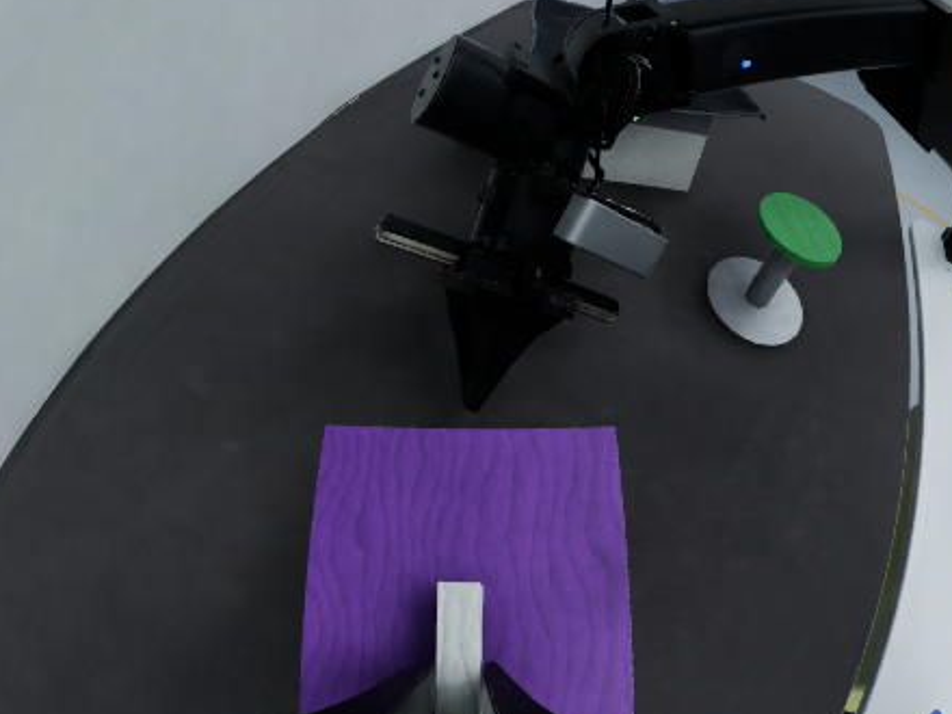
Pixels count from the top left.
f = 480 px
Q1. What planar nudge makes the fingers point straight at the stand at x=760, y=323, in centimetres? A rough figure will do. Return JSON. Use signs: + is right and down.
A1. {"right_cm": 23, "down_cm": -12}

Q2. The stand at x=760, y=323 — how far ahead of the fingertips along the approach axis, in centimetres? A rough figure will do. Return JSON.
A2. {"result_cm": 24}

